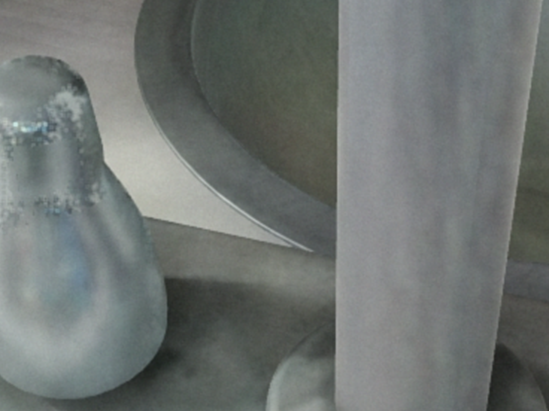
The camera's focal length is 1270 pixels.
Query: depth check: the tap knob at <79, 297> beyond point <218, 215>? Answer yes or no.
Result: no
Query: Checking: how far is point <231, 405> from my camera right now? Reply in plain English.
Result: Roughly 17.9 cm.
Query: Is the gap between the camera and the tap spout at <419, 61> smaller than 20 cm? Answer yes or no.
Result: yes
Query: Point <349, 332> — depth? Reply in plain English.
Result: About 15.4 cm from the camera.
